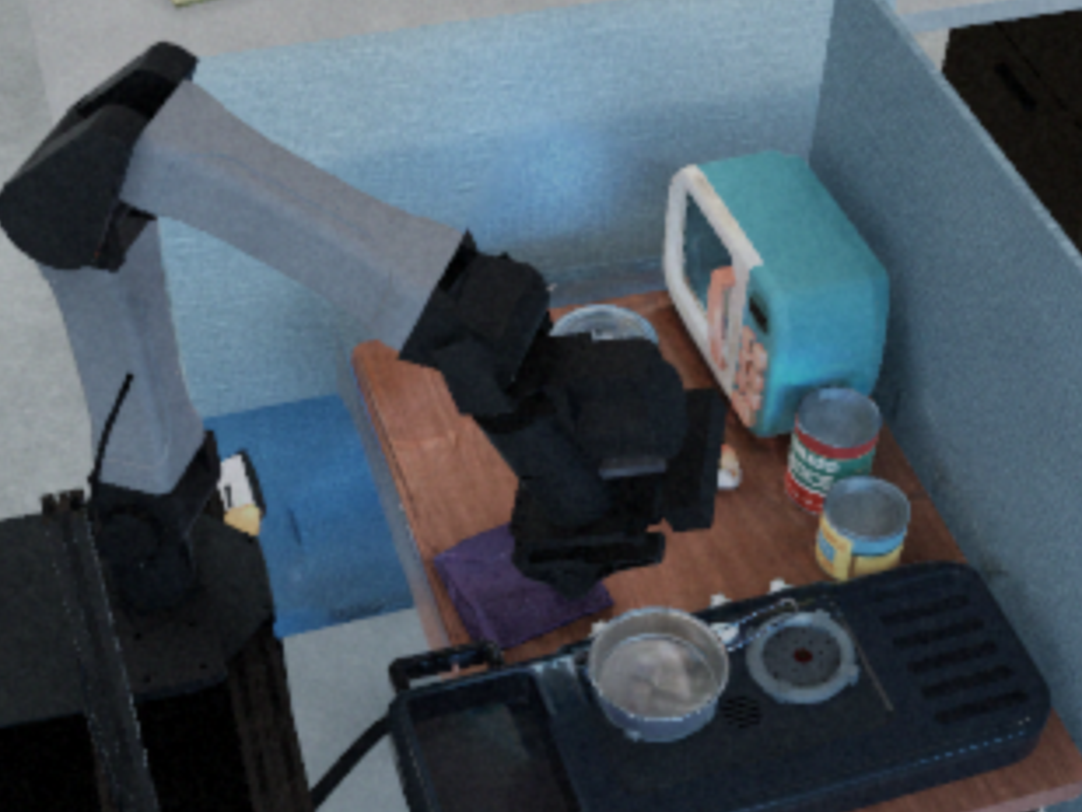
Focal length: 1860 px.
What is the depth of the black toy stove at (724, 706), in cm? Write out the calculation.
True span ≈ 46.0 cm
Opposite edges: (406, 797), (1011, 625)
Span in pixels = √((1011 − 406)² + (797 − 625)²) = 629 px
Depth = focal length × true span / span in pixels = 1860 × 46.0 / 629 = 136.0 cm
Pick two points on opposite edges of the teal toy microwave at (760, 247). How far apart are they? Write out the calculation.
True span ≈ 21.4 cm
Opposite edges: (717, 161), (828, 384)
Span in pixels = √((828 − 717)² + (384 − 161)²) = 249 px
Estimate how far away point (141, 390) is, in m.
1.179
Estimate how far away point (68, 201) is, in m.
1.043
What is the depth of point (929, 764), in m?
1.297
